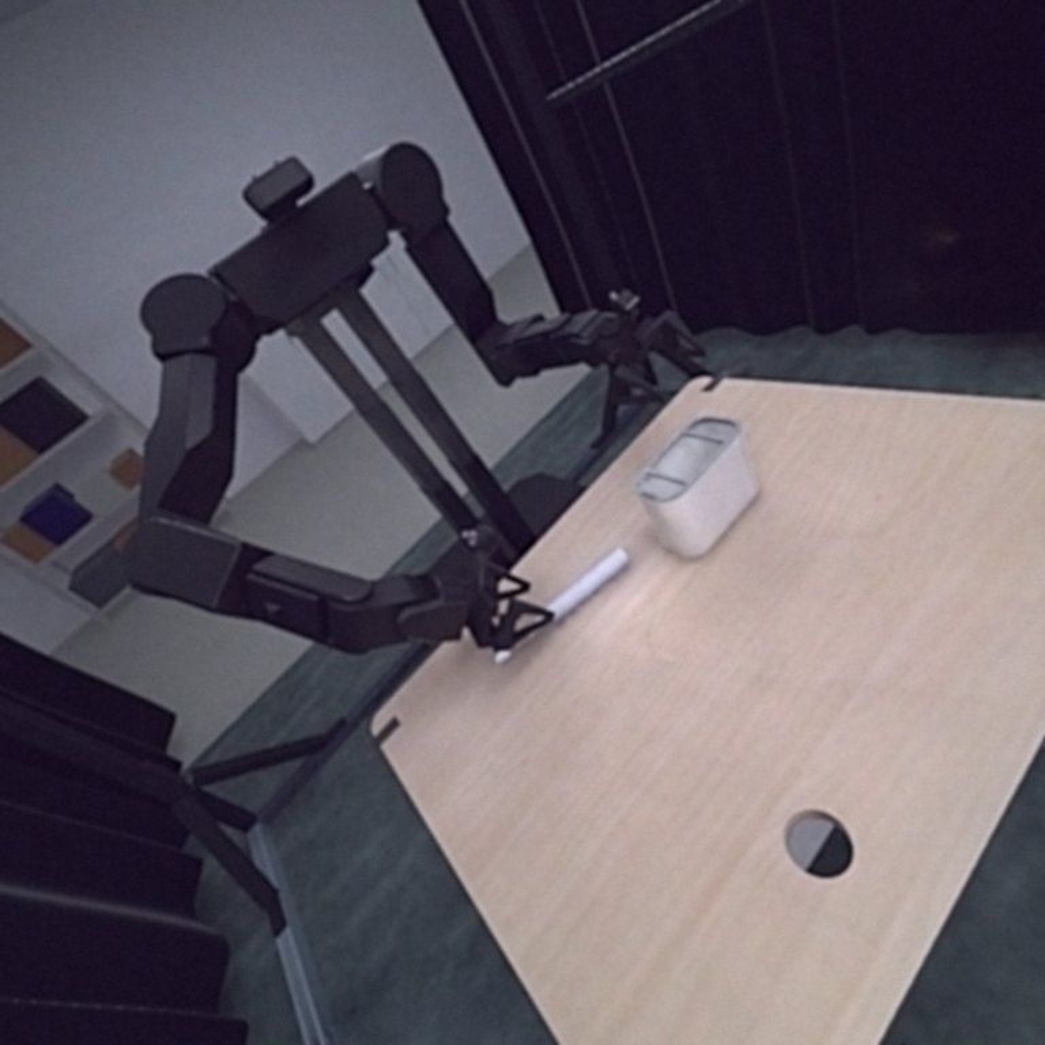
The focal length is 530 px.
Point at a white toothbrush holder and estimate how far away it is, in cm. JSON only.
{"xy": [671, 489], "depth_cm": 71.2}
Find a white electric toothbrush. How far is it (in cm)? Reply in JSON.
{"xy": [576, 592], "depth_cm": 71.4}
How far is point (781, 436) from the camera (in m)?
0.758
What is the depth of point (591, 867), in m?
0.496
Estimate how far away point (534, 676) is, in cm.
67.9
